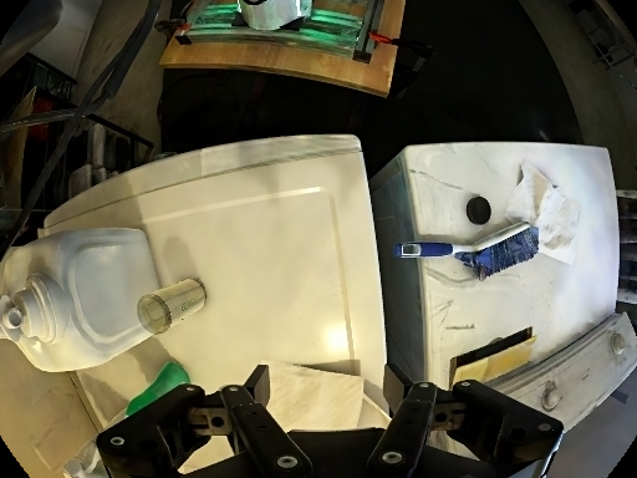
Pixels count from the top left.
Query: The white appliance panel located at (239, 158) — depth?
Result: 0.327 meters
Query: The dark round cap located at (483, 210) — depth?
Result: 0.394 meters
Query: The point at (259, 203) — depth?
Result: 0.331 meters
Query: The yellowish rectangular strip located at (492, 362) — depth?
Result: 0.393 meters
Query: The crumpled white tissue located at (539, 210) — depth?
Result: 0.395 meters
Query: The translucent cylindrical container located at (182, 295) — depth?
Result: 0.274 meters
